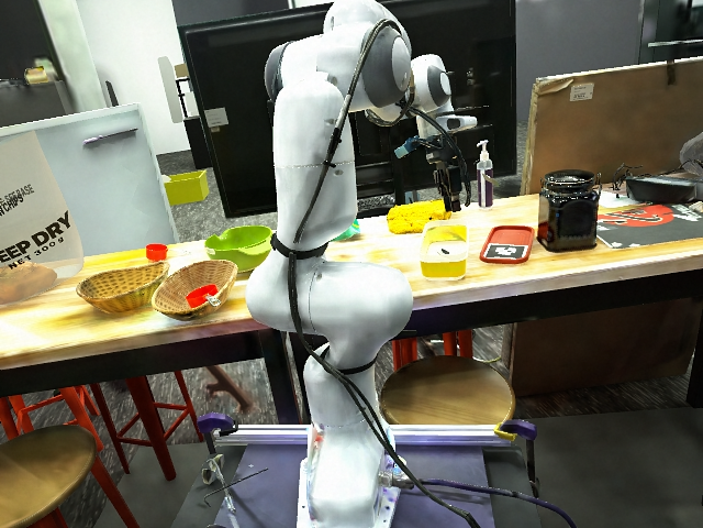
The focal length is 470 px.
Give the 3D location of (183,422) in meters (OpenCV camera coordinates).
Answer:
(-0.789, 0.748, 2.230)

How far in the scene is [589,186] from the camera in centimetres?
109.0

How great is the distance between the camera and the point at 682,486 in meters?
1.617

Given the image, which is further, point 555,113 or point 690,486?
point 690,486

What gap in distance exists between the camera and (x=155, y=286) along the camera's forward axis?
116.5 cm

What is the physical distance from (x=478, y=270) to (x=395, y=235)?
0.342 m

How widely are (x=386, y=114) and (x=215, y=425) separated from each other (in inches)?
28.84

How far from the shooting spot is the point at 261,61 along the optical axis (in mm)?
2139

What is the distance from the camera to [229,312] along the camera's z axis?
108.9cm

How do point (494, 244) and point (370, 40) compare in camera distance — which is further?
point (494, 244)

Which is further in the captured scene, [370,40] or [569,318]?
[569,318]

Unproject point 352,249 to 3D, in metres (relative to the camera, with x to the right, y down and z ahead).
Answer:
(0.002, -0.042, 1.354)

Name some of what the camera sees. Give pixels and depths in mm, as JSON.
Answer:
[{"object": "stool", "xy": [142, 393], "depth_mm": 1753}, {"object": "dark jar", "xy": [577, 230], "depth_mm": 1122}, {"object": "wicker basket", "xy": [103, 288], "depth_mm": 1231}]

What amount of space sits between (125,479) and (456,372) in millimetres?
1509

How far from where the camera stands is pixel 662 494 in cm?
160.0

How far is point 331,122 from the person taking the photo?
59.6 cm

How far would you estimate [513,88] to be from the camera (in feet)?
7.458

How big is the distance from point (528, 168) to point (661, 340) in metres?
1.055
